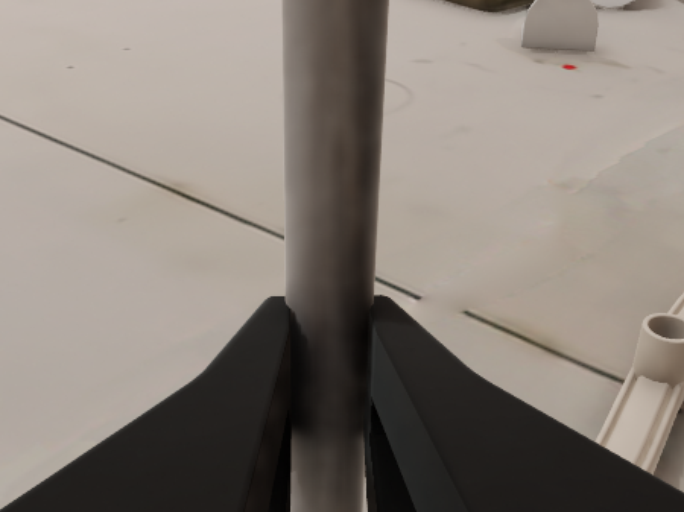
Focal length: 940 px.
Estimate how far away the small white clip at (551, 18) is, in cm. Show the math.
True size ≈ 3.9 cm
Endpoints: (525, 17), (597, 20)
Size in the image = √((597 - 525)² + (20 - 17)²) = 72 px
Depth = focal length · true size / size in the image = 940 · 3.9 / 72 = 50.9 cm
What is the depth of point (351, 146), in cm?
9.8
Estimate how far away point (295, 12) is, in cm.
9.1
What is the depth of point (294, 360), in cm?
11.6
